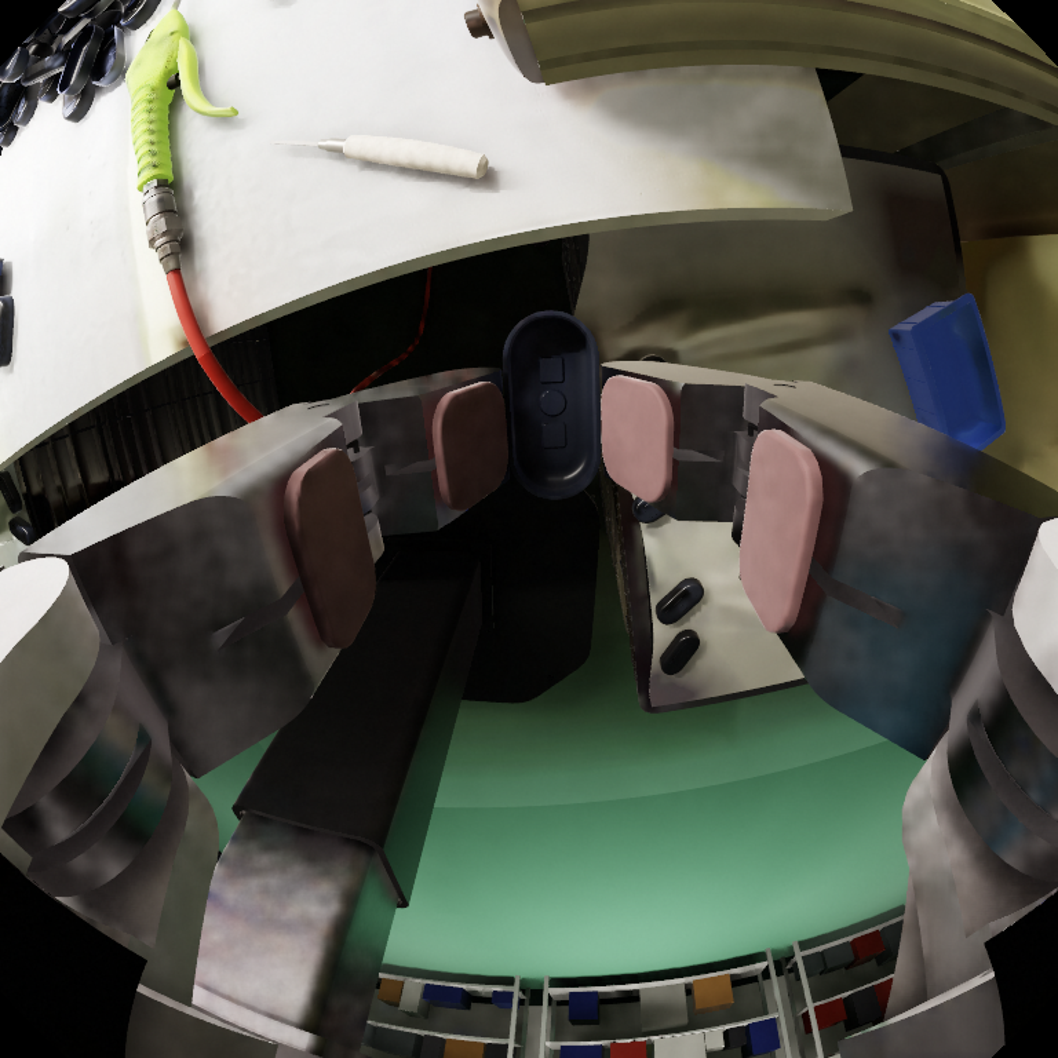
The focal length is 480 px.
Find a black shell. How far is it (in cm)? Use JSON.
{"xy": [695, 588], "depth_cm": 45.3}
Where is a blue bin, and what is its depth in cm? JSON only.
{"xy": [948, 382], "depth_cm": 35.6}
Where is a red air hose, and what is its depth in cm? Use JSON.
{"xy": [200, 351], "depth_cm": 19.3}
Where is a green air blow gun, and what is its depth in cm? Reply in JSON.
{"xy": [160, 194], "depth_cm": 15.3}
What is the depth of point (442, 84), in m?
0.149
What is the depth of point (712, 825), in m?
1.438
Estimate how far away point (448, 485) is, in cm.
11.2
